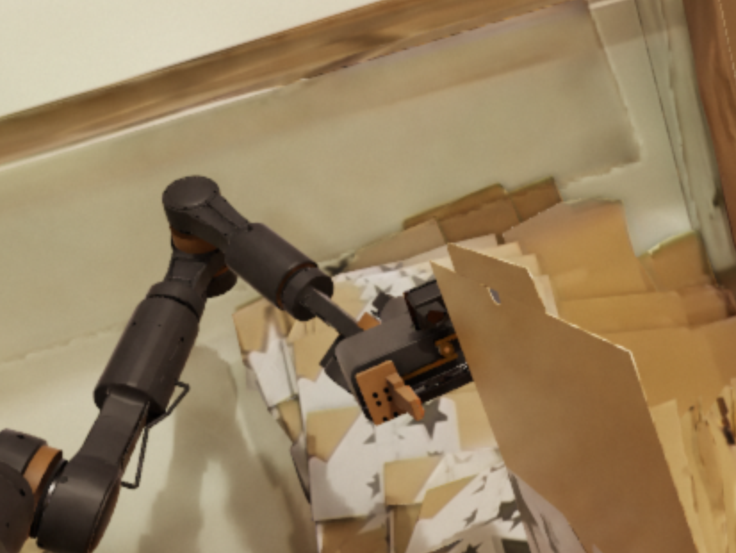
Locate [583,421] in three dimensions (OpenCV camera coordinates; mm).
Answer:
(80, 54, 307)

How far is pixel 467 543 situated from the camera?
881 mm

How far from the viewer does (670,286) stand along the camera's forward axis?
4.197 feet

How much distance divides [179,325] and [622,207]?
2.291 feet

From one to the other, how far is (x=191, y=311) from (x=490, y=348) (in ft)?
1.847

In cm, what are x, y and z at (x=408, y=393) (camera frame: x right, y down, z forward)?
(2.6, 7.4, 53.2)

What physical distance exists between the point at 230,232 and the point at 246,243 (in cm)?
3.7

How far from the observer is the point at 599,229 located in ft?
4.072

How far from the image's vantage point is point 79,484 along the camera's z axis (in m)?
0.740

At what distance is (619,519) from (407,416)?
823 mm

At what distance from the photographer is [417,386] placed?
585 millimetres

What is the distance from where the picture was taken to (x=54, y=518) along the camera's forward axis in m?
0.728

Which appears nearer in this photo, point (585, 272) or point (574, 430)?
point (574, 430)

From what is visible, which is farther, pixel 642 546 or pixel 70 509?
pixel 70 509

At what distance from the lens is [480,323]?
16.73 inches

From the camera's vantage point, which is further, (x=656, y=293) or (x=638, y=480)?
(x=656, y=293)

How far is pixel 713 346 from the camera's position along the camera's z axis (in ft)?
3.916

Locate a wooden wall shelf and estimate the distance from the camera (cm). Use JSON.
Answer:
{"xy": [398, 11], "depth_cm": 97.4}
